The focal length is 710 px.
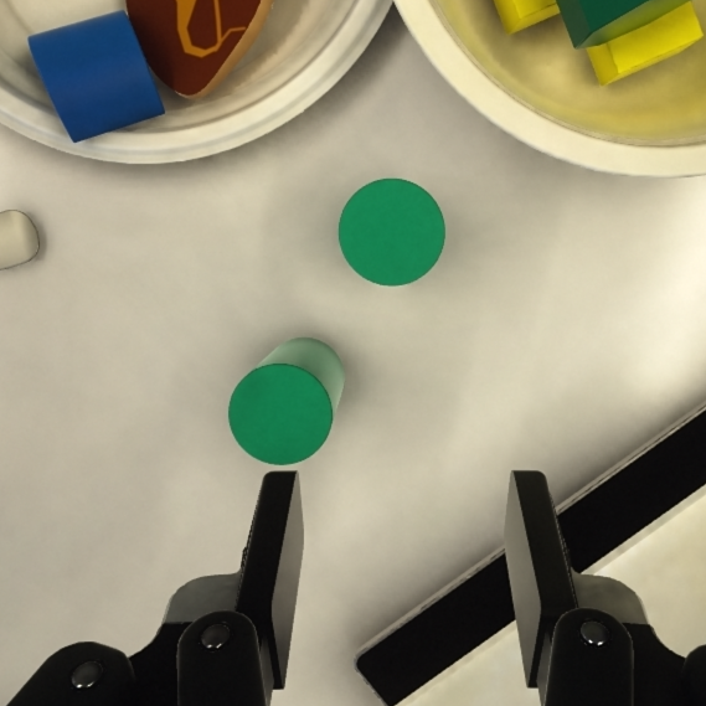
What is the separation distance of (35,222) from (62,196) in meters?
0.013

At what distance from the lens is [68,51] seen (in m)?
0.210

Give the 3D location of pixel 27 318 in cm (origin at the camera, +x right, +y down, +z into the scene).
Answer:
(-11.2, -1.2, 25.4)

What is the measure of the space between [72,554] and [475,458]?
0.150 metres

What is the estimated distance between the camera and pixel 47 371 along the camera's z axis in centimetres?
25.6

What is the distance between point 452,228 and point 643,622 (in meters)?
0.154

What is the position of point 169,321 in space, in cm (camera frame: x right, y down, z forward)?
(-6.4, -1.1, 25.2)

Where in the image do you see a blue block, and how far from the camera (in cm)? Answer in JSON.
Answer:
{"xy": [103, 88], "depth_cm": 21.4}

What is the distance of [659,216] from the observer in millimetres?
238

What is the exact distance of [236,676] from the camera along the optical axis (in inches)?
4.14

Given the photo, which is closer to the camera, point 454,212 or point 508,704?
point 508,704

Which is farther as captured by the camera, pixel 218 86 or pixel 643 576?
pixel 218 86

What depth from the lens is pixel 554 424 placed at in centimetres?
25.1

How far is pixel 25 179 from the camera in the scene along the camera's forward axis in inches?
9.72

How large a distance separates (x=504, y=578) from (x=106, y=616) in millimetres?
146

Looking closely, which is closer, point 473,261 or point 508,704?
point 508,704

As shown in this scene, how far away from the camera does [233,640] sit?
0.363 feet

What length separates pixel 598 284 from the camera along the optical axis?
0.243m

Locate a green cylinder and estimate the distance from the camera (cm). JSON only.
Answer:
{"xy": [391, 232], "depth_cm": 18.5}
